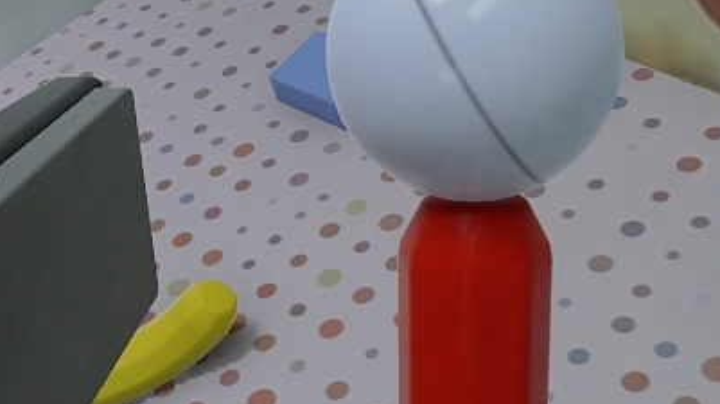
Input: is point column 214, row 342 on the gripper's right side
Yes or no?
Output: No.
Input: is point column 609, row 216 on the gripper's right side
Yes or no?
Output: Yes.
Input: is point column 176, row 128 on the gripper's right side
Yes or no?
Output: No.
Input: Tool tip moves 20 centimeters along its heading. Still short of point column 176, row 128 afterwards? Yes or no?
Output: Yes.
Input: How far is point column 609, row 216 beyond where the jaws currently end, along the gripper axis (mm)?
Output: 230
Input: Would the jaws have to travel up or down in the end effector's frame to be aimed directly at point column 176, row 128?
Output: down
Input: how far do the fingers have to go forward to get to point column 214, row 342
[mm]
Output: 212
